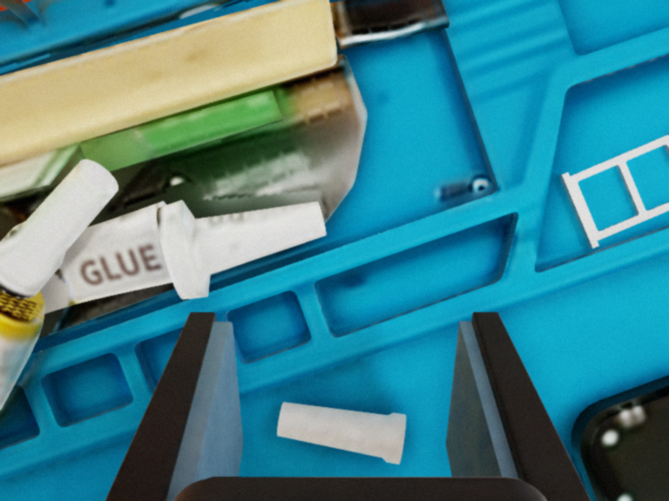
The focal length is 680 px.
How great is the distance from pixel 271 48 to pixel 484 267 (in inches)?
2.42

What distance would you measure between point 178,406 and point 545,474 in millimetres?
49

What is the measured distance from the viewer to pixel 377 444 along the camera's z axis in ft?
0.44

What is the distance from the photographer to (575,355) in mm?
142

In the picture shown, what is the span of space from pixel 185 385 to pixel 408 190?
6.5cm

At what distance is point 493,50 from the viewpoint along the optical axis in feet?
0.45

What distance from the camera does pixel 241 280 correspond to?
0.14 meters

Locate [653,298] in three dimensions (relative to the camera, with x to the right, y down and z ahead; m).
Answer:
(0.066, 0.010, 0.141)

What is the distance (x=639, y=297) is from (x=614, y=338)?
0.40 inches

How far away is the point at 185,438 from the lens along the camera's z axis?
0.09 m

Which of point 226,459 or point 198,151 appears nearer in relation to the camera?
point 226,459

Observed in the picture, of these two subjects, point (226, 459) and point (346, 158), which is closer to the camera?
point (226, 459)

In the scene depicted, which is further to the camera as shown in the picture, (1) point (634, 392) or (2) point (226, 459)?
(1) point (634, 392)

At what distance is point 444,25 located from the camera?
132 millimetres

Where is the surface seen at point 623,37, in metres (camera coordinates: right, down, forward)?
(0.060, -0.044, 0.141)

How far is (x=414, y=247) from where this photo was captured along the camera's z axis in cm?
14.1

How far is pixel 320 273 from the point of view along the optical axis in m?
0.14
